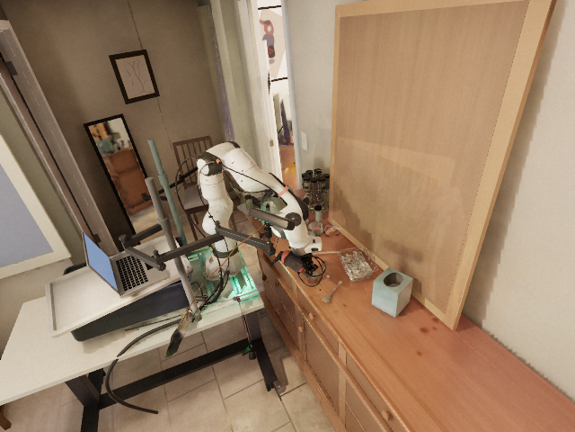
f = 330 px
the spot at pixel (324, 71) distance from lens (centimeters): 171
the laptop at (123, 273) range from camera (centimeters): 158
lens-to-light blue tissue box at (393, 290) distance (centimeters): 127
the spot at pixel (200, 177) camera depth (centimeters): 149
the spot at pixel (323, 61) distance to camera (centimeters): 169
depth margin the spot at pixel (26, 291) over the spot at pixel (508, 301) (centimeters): 106
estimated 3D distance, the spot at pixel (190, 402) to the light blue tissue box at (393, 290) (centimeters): 150
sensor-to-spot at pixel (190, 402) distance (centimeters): 200
